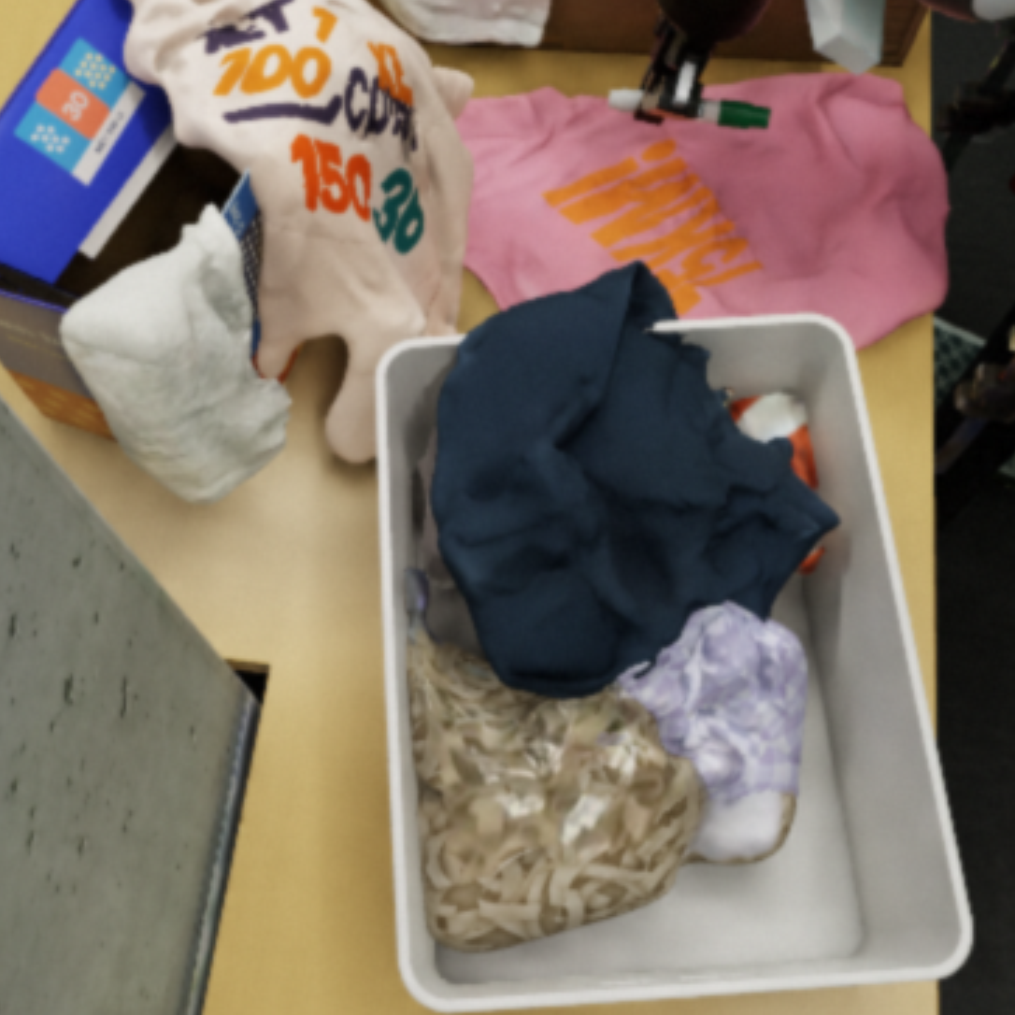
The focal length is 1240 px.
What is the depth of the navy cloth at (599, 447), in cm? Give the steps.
Actual size ≈ 21.8 cm
Opposite edges: (533, 297), (681, 630)
Apparent size = sqrt((681 - 533)^2 + (630 - 297)^2) = 364 px
Distance = focal length * actual size / apparent size = 1240 * 21.8 / 364 = 74.3 cm
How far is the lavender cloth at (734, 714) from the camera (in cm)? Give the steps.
Actual size ≈ 9.2 cm
Opposite edges: (685, 757), (804, 656)
Apparent size = sqrt((804 - 685)^2 + (757 - 656)^2) = 156 px
Distance = focal length * actual size / apparent size = 1240 * 9.2 / 156 = 73.1 cm
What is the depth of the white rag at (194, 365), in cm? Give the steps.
Actual size ≈ 10.3 cm
Opposite edges: (109, 423), (252, 327)
Apparent size = sqrt((252 - 109)^2 + (423 - 327)^2) = 172 px
Distance = focal length * actual size / apparent size = 1240 * 10.3 / 172 = 74.3 cm
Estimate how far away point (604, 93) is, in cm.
103.4
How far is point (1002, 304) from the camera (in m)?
1.797
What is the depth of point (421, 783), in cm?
74.0
